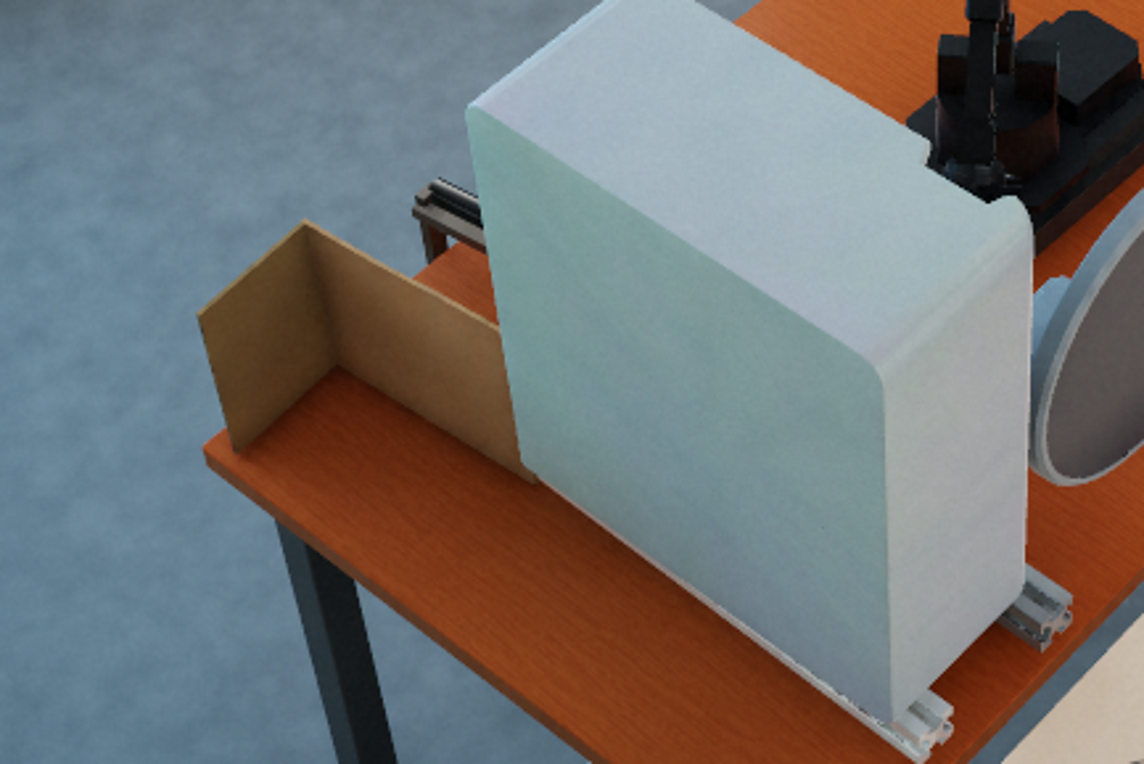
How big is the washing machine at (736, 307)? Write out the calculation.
Actual span ≈ 49.6 cm
Endpoints: (465, 112), (1024, 514)
Span in pixels = √((1024 - 465)² + (514 - 112)²) = 689 px
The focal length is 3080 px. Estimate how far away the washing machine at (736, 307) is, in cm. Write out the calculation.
Distance = focal length × actual span / span in pixels = 3080 × 49.6 / 689 = 221.7 cm
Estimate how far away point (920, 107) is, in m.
2.676
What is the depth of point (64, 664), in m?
3.254
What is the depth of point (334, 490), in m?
2.474
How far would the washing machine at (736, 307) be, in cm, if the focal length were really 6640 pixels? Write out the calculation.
Distance = focal length × actual span / span in pixels = 6640 × 49.6 / 689 = 478.0 cm
